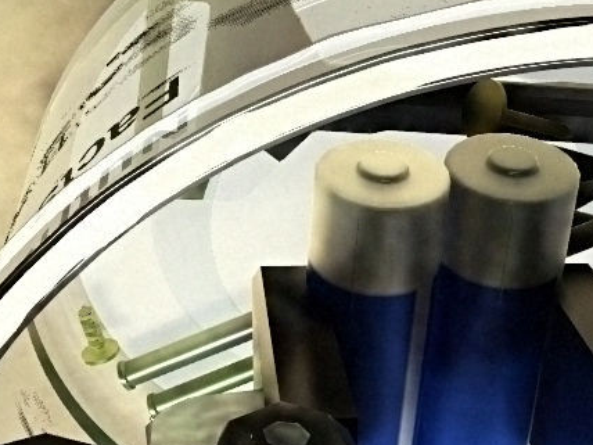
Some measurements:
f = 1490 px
Q: How far from the camera would you say the long nail at pixel (180, 355) is, in cm? A rough figure will do. Just the number.
A: 20
Q: So how far away from us is the spot at (564, 176) in this picture, in cm? A rough figure will do. Just the number.
A: 16
Q: Q: distance between the long nail at pixel (180, 355) and the spot at (564, 176), in cm? A rough figure will do. Just the number.
A: 6
Q: Depth to the spot at (376, 286), please. I need it in cm. A rough figure will do. Just the number.
A: 15
